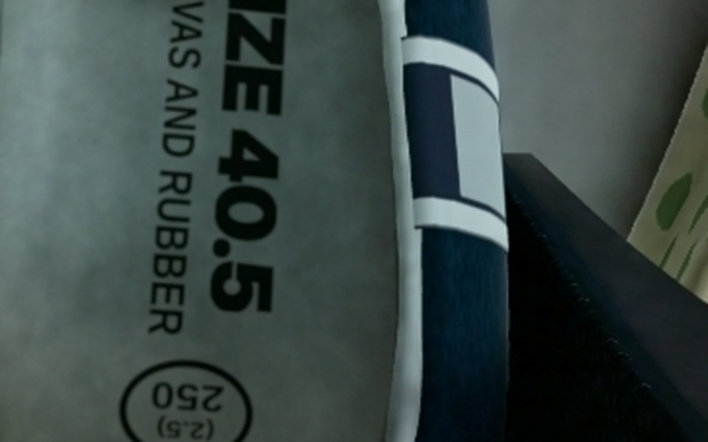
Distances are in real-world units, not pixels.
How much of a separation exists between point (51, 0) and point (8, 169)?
0.94 inches

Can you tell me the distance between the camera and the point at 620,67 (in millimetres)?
247

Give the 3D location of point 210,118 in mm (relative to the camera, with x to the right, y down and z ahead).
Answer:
(-19, -14, 133)

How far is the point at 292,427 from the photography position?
5.13 inches

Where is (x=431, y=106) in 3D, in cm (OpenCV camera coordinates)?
(0.7, -1.0, 9.3)

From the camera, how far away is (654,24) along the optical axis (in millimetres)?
249

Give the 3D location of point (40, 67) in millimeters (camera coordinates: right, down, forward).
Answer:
(-42, -20, 129)

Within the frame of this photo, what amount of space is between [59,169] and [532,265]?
6.1 centimetres

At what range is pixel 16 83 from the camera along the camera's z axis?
128 mm

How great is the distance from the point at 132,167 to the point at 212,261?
0.02 meters

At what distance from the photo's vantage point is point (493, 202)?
0.10 meters

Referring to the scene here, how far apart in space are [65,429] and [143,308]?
1.8 cm

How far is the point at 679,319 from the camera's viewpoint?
95mm

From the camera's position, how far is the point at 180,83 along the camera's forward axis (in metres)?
0.13

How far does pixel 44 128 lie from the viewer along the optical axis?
0.13 m

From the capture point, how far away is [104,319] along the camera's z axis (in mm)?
127

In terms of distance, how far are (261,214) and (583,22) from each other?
14.0cm
